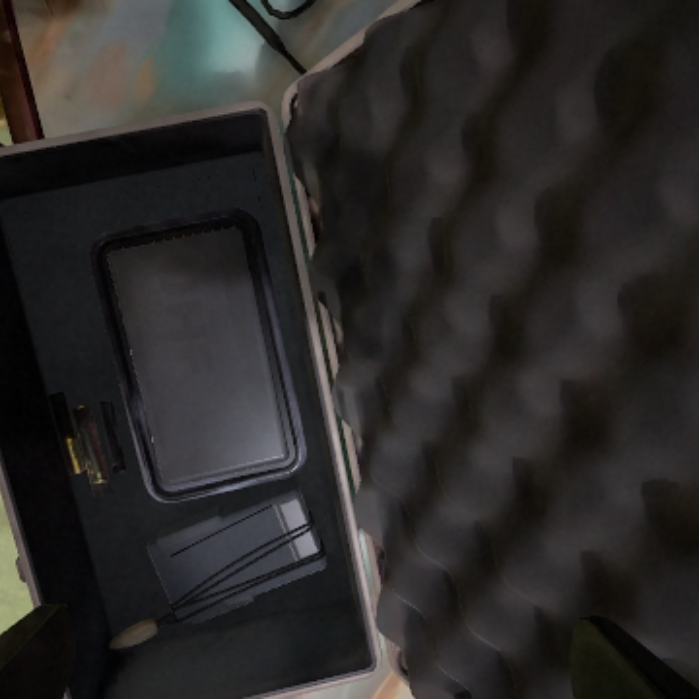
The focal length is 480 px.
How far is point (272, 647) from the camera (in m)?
0.253
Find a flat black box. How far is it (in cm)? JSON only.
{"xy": [175, 344], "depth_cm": 24.3}
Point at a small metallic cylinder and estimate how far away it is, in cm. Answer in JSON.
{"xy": [90, 437], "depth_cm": 25.7}
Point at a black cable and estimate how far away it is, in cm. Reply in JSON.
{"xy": [261, 20], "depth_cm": 25.4}
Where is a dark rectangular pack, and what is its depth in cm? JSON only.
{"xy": [193, 552], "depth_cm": 26.0}
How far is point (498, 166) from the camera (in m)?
0.130
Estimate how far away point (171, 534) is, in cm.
25.8
